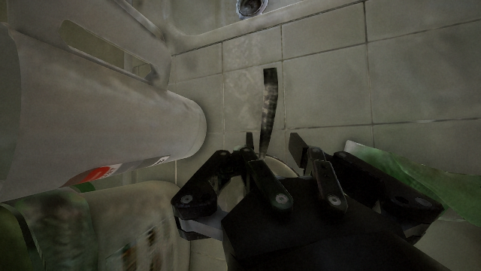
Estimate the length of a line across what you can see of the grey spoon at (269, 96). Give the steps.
Actual size ≈ 9.1 cm
Edges: (266, 152), (271, 67)
Size in pixels = sqrt((271 - 266)^2 + (152 - 67)^2) = 85 px
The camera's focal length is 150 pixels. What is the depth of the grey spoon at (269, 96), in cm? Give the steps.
Distance = focal length * actual size / size in pixels = 150 * 9.1 / 85 = 16.1 cm
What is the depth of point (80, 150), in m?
0.12
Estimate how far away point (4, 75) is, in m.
0.14
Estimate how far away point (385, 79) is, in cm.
19.2
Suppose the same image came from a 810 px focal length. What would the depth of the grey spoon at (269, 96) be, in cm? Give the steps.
Distance = focal length * actual size / size in pixels = 810 * 9.1 / 85 = 86.7 cm
